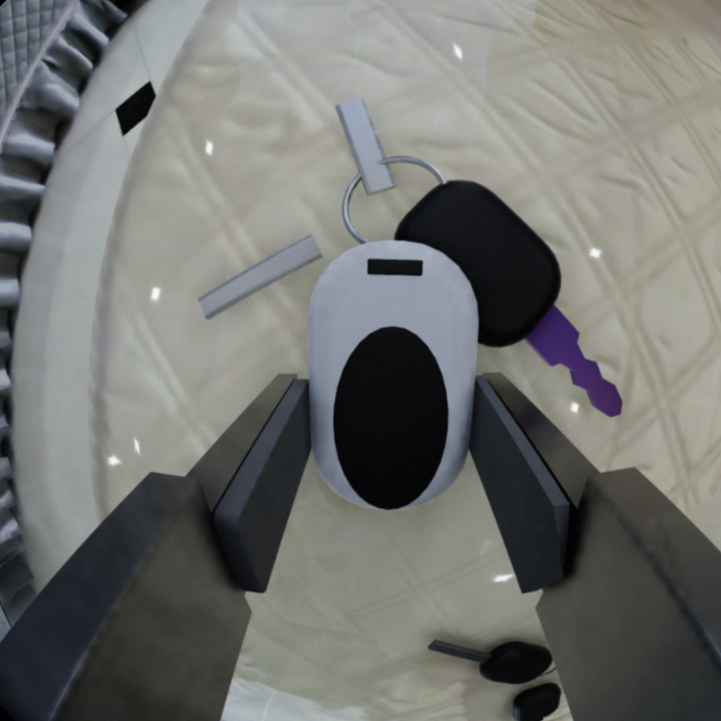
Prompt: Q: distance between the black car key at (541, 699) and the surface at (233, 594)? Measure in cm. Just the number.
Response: 19.5

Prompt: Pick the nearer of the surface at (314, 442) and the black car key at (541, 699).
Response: surface at (314, 442)

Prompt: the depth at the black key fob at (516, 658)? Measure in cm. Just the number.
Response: 10.5

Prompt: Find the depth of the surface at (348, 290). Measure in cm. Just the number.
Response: 6.3

